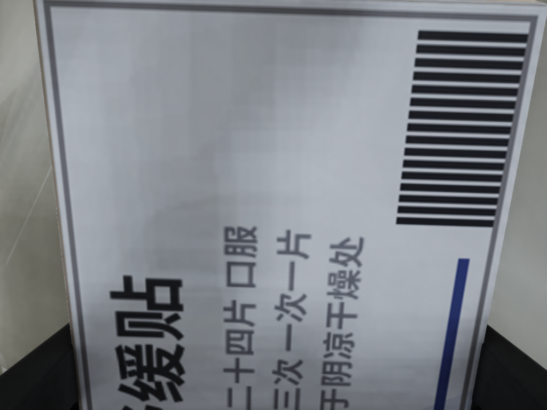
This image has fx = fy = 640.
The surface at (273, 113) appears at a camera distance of 8 centimeters.
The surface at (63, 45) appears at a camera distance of 8 centimeters.
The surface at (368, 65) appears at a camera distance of 8 centimeters.
